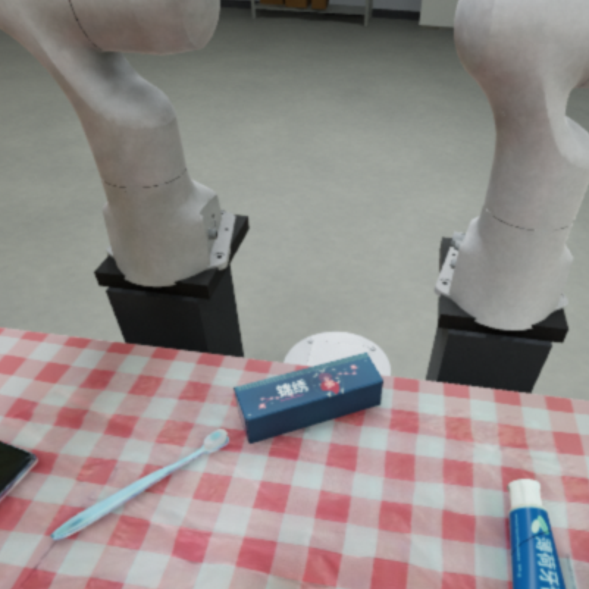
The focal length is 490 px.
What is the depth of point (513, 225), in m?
0.58
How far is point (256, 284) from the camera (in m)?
1.94
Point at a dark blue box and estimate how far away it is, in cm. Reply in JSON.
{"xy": [357, 387], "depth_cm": 54.5}
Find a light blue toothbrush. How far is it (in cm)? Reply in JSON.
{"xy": [140, 485], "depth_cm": 49.0}
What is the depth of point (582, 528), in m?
0.48
